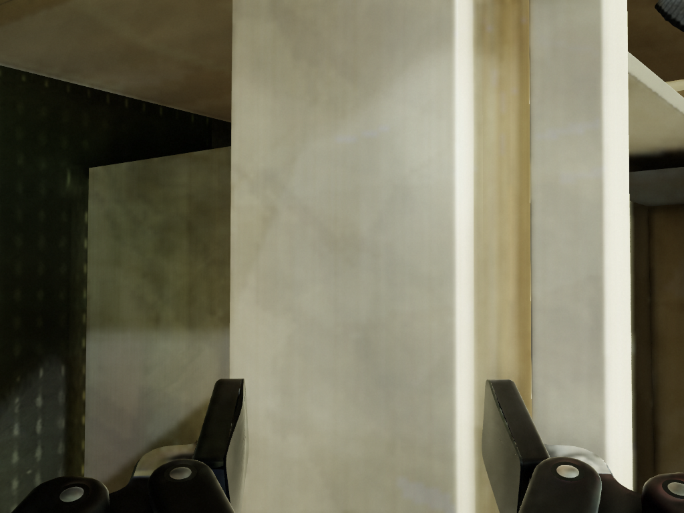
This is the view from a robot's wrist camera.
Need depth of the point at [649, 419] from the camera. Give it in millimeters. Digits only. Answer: 612
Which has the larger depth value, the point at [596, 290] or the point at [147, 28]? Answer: point at [147, 28]
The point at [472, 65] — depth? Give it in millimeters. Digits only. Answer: 222
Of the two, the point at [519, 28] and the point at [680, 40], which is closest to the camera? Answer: point at [519, 28]
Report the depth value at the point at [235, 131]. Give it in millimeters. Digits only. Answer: 273
